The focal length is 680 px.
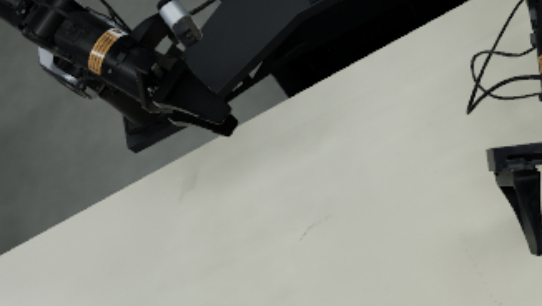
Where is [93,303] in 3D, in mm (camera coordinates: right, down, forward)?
(-231, 197, 928)

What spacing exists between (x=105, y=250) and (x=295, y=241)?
283 mm

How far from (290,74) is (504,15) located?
1.934 feet

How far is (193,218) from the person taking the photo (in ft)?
3.000

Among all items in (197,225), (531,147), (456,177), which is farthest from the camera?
(197,225)

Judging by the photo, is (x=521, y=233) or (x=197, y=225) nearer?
(x=521, y=233)

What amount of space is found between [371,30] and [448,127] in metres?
0.434

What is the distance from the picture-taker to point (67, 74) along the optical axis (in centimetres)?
84.4

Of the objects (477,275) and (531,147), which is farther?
(477,275)

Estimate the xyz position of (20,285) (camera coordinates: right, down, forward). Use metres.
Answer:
(-0.347, 0.184, 0.998)

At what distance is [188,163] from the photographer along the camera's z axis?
95.7 cm

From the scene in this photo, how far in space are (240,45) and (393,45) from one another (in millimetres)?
218

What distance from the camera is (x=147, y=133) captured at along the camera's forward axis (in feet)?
3.206

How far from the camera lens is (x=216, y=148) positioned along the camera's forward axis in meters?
0.946

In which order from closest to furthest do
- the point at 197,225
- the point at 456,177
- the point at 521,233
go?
1. the point at 521,233
2. the point at 456,177
3. the point at 197,225

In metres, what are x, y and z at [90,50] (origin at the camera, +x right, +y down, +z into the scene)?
(-0.192, -0.110, 0.752)

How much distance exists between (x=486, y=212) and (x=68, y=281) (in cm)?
56.8

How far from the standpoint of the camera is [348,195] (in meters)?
0.827

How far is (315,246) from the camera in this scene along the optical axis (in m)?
0.818

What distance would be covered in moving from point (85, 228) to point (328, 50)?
518 mm

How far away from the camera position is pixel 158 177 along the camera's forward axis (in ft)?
3.185

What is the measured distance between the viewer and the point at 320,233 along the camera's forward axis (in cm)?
82.3

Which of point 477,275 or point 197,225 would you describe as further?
point 197,225
